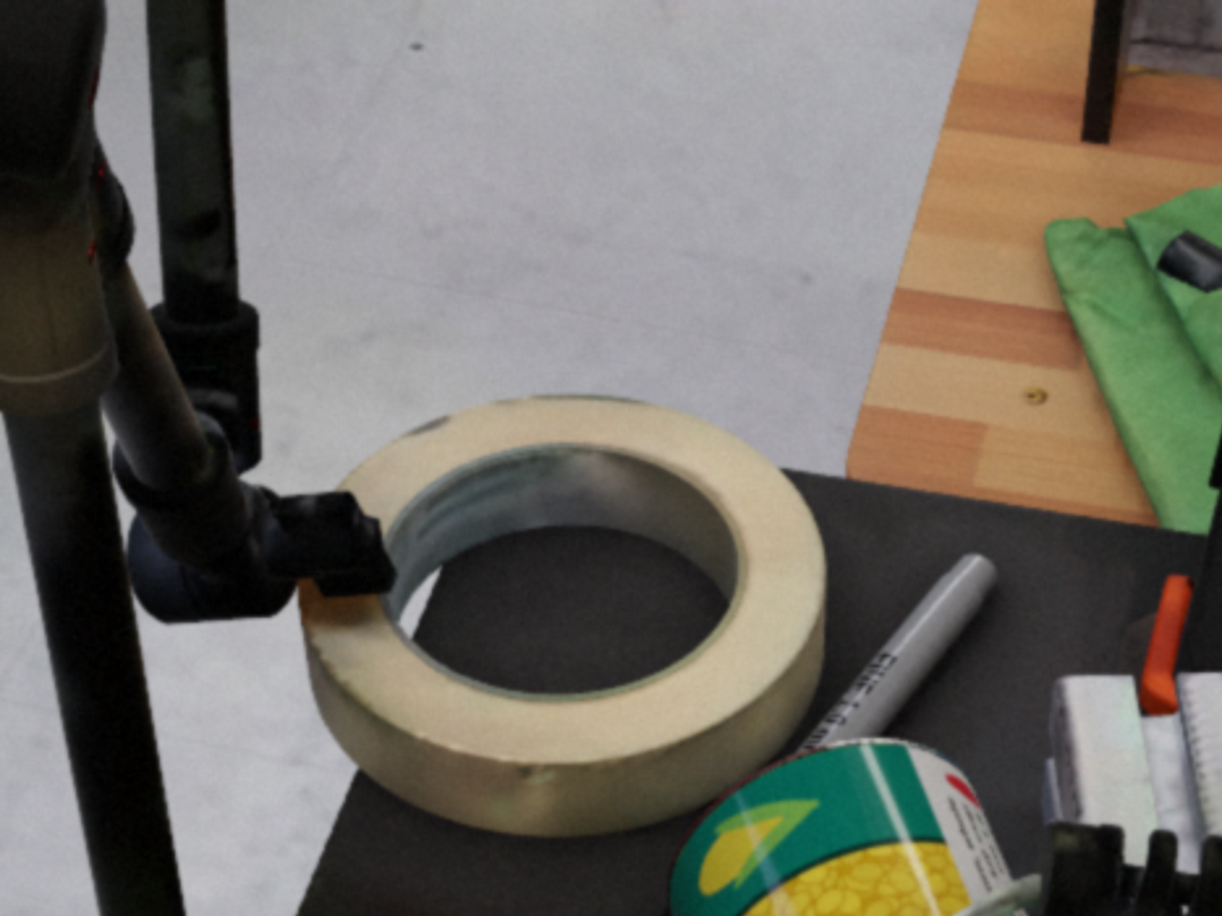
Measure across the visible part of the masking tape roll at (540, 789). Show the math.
Real size ~ 11.2 cm
Opposite edges: (301, 616), (824, 616)
Size in the image = 824 - 301 = 523 px
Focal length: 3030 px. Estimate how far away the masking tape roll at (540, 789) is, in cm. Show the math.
Distance = focal length * real size / size in the image = 3030 * 11.2 / 523 = 64.9 cm
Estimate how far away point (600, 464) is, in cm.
68.7
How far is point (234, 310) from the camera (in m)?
0.612
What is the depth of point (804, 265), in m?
1.927
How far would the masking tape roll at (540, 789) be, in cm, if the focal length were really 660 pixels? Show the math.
Distance = focal length * real size / size in the image = 660 * 11.2 / 523 = 14.1 cm
